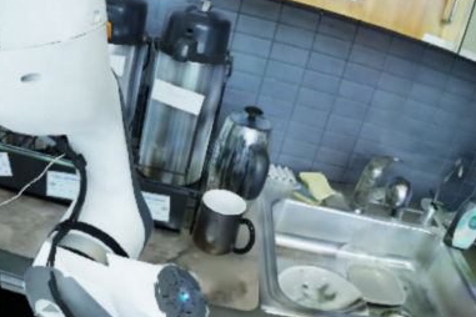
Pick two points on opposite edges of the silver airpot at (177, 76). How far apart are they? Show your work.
Physical size ≈ 15.0 cm
Edges: (152, 73), (224, 83)
Size in pixels = sqrt((224 - 152)^2 + (83 - 73)^2) = 73 px
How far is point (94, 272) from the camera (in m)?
0.408
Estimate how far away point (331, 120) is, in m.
1.174
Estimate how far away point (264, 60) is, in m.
1.113
